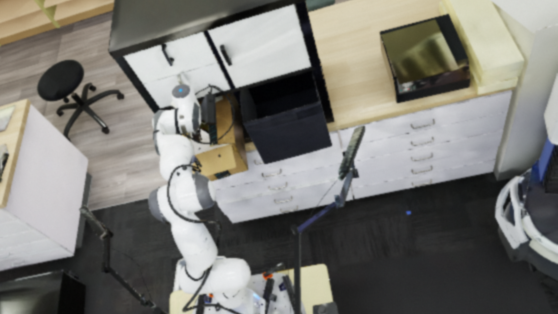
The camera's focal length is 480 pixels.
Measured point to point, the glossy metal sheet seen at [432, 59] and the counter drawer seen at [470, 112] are 1.1 feet apart.
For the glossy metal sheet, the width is 0.8 feet.
